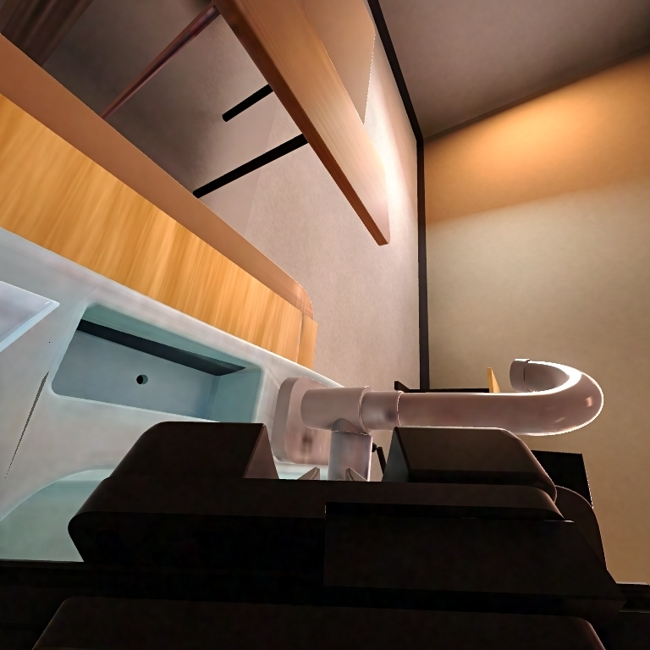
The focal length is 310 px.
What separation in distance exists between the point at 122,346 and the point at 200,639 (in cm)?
15.9

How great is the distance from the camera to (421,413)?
0.160 m

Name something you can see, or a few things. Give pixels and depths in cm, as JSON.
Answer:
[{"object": "grey faucet spout", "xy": [558, 398], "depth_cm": 13.7}]

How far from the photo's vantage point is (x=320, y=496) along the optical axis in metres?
0.038

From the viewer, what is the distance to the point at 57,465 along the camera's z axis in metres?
0.100

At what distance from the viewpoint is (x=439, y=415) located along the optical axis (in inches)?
6.12

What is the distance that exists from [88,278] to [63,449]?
2.32 inches

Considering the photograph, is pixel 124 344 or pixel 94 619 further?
pixel 124 344

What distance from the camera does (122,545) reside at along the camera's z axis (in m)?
0.043

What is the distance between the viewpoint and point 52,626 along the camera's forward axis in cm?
2.7

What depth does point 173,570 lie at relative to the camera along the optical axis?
3.7cm

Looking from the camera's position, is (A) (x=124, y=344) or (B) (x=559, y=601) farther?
(A) (x=124, y=344)

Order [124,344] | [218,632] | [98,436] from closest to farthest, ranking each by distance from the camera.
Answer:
[218,632], [98,436], [124,344]

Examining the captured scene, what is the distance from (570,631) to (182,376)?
0.614ft

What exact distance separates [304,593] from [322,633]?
0.033 feet

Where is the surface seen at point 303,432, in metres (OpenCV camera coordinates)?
(-0.013, 0.067, 0.194)

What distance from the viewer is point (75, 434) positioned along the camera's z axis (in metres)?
0.105

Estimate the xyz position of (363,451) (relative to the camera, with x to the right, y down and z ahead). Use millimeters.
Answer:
(21, 69, 172)
